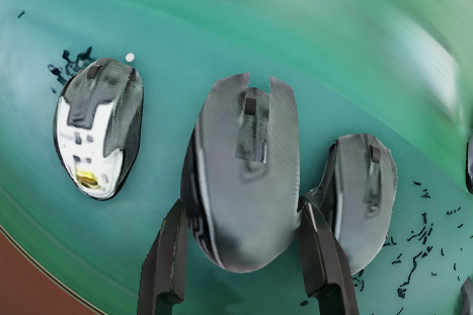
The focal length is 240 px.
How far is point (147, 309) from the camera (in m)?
0.07
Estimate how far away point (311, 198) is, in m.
0.17
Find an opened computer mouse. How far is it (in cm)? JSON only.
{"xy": [106, 133], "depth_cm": 15.3}
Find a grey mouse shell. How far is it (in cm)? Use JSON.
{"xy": [240, 221], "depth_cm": 10.4}
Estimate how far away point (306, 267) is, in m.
0.10
